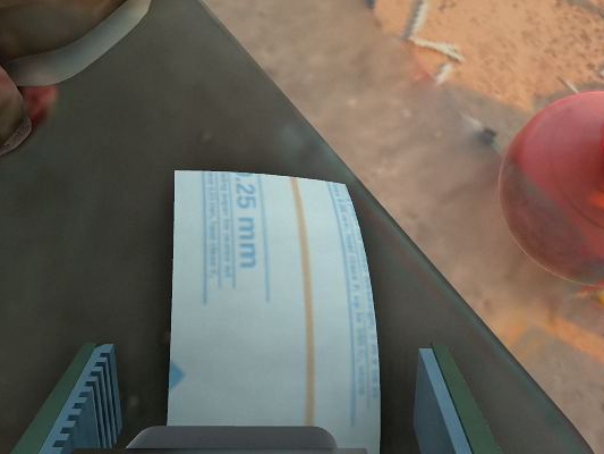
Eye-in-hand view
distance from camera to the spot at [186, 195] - 7 in
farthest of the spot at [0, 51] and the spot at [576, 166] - The spot at [576, 166]
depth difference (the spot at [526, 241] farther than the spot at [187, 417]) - 36 in
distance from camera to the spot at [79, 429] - 5 in
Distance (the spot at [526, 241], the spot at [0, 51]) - 39 in
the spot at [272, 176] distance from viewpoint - 7 in
